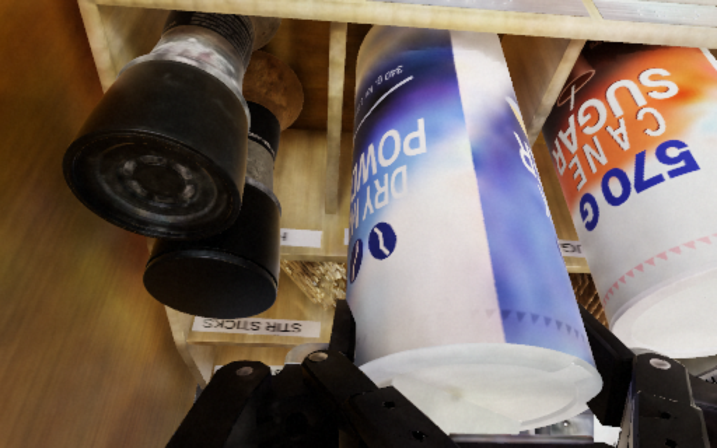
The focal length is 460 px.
The Euclidean distance from the gripper fingertips to the seasoning container at pixel (170, 189) is 11.3 centimetres.
